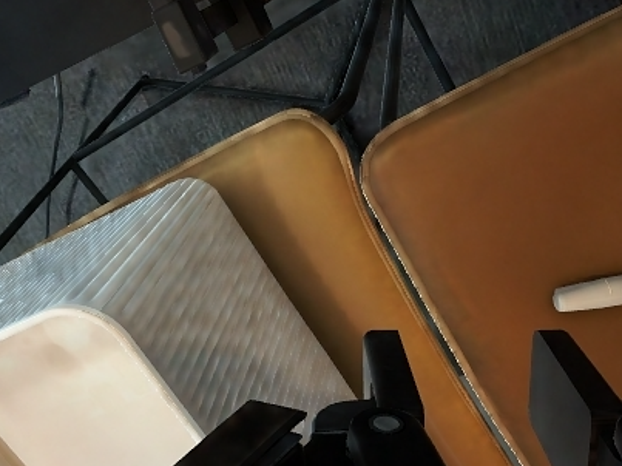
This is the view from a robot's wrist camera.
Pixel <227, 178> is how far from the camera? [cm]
46.0 centimetres
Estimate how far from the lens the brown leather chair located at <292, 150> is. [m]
0.433 metres
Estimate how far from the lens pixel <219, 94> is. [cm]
121.6 centimetres
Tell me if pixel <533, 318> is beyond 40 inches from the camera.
no
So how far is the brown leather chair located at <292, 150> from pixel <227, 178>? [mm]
49 millimetres
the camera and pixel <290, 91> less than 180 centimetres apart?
yes
